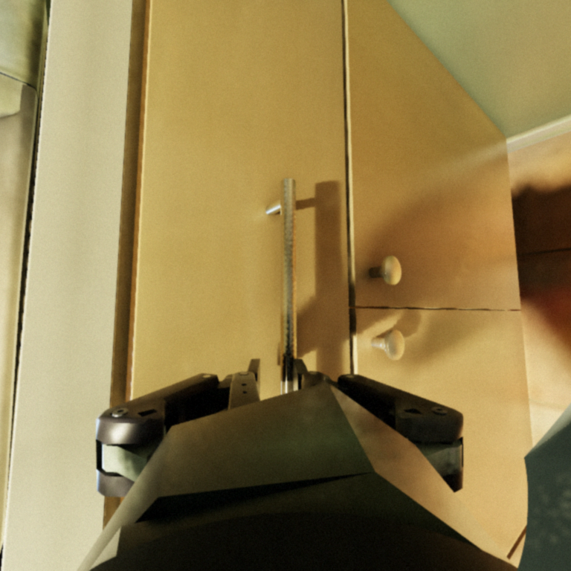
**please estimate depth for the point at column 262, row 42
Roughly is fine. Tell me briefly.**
9 in, roughly.

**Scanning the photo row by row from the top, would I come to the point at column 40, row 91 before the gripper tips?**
Yes.

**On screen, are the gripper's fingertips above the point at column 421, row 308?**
No.

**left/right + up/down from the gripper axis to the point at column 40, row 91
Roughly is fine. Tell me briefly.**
Move 9 in left and 10 in up.

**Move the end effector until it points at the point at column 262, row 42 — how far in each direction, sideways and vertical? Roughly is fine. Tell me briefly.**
The move is 1 in left and 11 in up.

